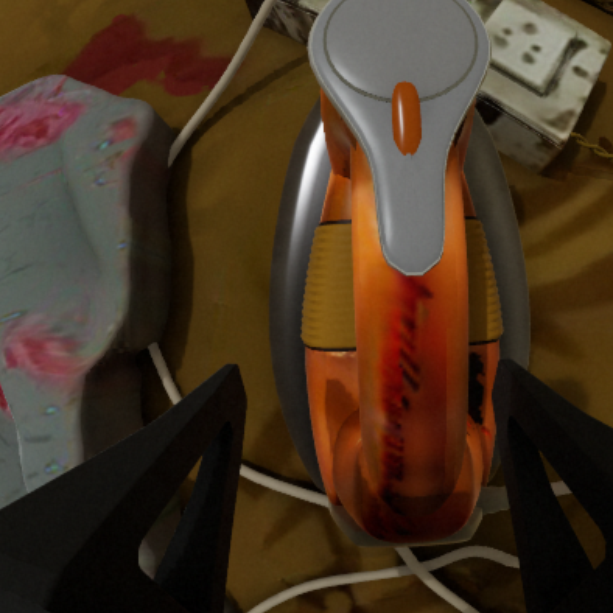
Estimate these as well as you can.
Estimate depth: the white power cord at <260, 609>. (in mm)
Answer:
~223 mm.
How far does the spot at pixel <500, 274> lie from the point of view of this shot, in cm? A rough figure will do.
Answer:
~17 cm.
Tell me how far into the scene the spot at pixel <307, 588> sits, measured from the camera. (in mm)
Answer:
~223 mm.
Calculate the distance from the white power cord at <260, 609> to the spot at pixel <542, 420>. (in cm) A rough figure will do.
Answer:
~23 cm.
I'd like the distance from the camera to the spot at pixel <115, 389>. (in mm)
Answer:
~224 mm.
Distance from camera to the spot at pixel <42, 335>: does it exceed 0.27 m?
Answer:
No.
